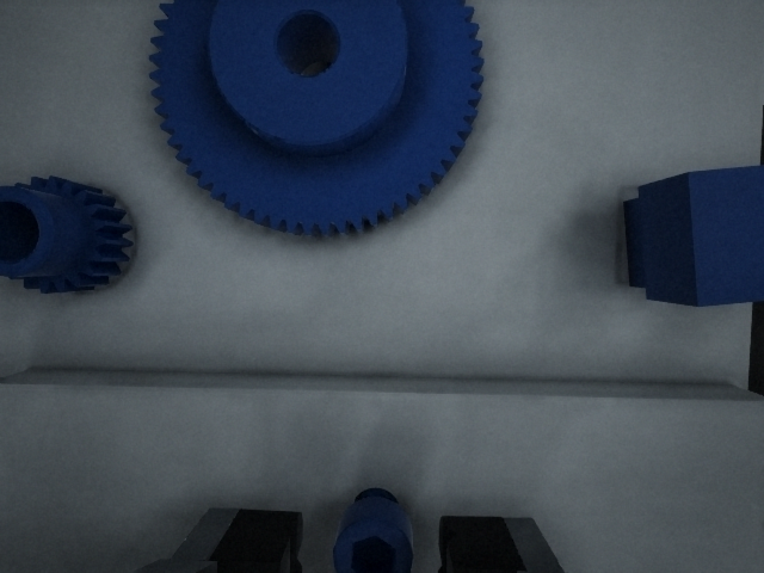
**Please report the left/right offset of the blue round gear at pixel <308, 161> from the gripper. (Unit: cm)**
Left by 1.2 cm.

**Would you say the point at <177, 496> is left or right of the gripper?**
Left.

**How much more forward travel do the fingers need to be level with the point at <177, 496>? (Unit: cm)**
1.0 cm.

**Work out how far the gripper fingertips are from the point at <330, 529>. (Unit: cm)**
1.3 cm.

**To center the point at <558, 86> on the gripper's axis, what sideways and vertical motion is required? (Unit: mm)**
Right by 38 mm, up by 84 mm.

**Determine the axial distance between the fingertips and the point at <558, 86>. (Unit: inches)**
0.9 in.

